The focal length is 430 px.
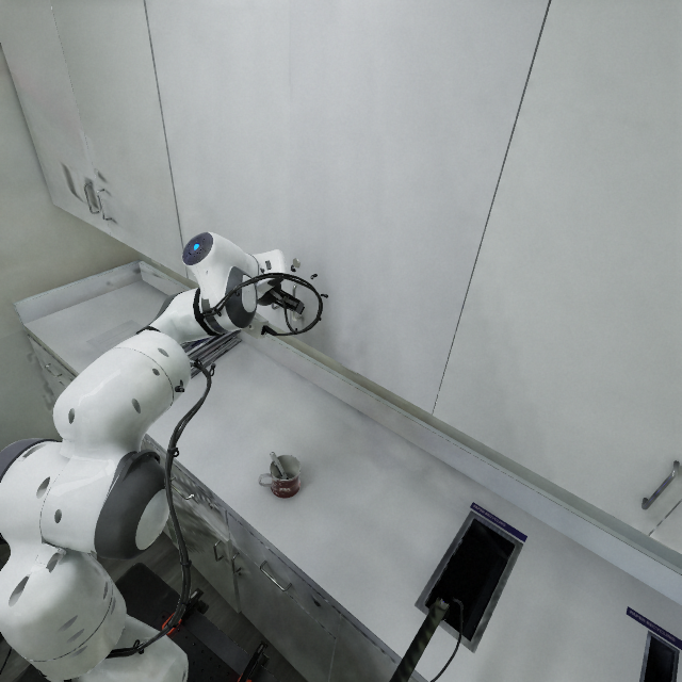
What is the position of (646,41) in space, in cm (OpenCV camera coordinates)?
(35.6, -35.0, 50.5)

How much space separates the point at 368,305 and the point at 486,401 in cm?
31.9

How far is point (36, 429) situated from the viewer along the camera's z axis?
7.213 ft

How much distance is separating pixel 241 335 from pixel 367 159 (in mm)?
1264

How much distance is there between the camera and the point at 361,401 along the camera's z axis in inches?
63.30

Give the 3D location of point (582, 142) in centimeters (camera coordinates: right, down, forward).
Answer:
(32.6, -26.9, 58.6)

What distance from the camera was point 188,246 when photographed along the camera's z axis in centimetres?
77.4

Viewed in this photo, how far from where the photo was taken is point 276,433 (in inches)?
60.06

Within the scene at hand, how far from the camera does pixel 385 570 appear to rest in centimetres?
117.2

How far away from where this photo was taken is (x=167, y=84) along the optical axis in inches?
41.34

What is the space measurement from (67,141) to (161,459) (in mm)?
1142

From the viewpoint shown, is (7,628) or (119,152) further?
(119,152)

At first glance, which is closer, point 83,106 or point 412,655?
point 412,655

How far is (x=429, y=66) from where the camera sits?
2.179ft

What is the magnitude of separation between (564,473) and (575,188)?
0.531 meters

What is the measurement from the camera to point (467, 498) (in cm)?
137.1

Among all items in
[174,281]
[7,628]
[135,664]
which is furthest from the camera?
[174,281]

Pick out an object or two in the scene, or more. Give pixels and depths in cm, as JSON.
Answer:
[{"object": "drawer", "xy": [299, 587], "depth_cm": 122.0}, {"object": "door", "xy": [31, 25], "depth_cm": 130.5}]
